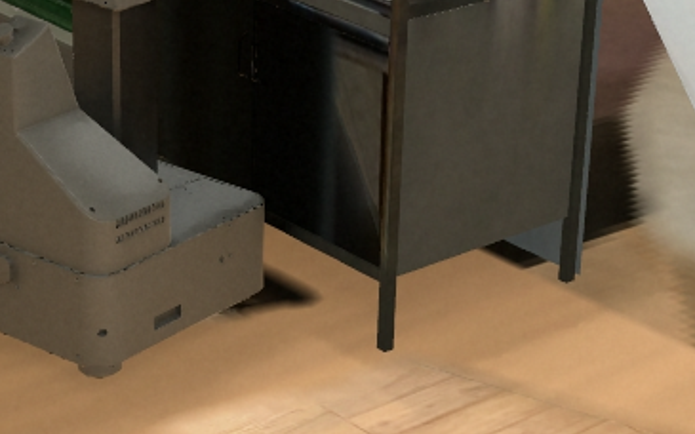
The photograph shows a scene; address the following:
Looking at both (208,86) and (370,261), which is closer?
(370,261)

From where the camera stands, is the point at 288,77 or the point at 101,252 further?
the point at 288,77

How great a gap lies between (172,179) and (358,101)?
478 mm

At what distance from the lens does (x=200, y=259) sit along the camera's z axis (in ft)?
12.876

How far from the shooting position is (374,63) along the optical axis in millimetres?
3815

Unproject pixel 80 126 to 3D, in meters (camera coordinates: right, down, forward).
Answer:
(-0.494, -0.168, 3.813)

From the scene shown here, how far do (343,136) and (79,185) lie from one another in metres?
0.536

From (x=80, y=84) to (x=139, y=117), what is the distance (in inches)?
5.04

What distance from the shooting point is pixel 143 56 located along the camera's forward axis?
3.922m

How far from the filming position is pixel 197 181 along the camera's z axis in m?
4.135

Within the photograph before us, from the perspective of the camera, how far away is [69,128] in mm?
3795

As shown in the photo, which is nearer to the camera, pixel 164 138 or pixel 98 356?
pixel 98 356

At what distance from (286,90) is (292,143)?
10.8cm

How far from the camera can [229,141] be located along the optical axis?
4.230 metres

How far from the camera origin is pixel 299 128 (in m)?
4.037

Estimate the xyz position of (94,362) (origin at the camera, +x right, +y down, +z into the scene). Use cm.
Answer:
(-46.5, 26.7, 378.7)

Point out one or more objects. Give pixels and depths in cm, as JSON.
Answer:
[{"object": "black cabinet", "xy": [330, 147], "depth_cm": 397.8}]

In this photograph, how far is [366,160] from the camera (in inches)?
153.64
